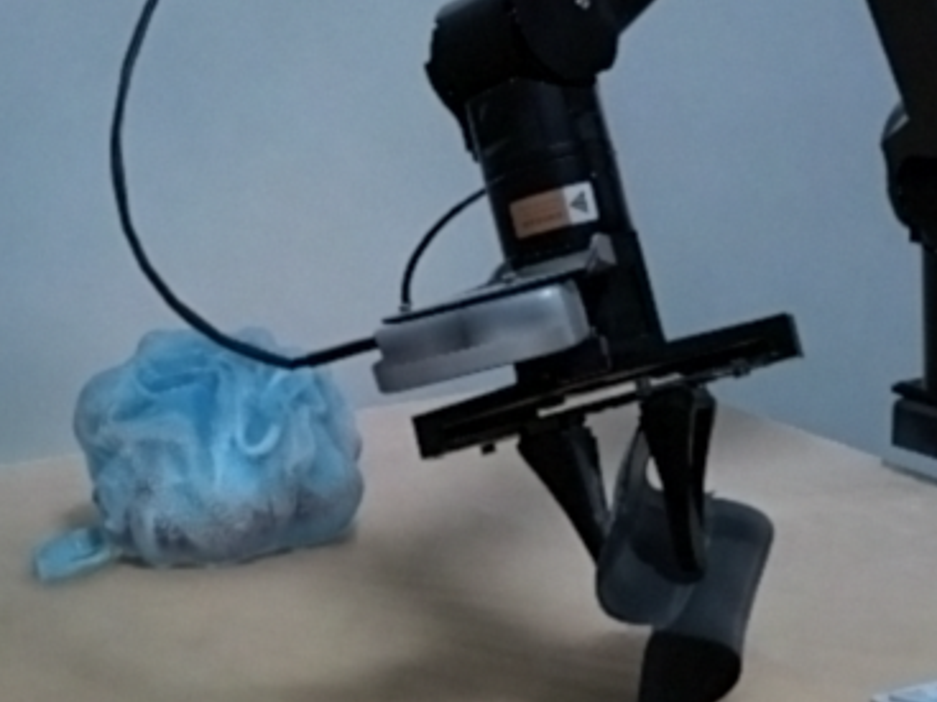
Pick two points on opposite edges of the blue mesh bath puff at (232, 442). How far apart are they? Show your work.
Actual span ≈ 14.5 cm
Opposite edges: (82, 455), (362, 431)
Span in pixels = √((362 - 82)² + (455 - 431)²) = 281 px
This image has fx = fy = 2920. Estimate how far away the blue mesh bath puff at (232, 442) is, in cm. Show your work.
Depth = focal length × actual span / span in pixels = 2920 × 14.5 / 281 = 150.7 cm
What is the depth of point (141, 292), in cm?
171.9
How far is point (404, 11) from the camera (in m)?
1.784
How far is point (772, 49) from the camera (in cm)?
198.0
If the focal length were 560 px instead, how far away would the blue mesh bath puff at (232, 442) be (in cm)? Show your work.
Depth = focal length × actual span / span in pixels = 560 × 14.5 / 281 = 28.9 cm
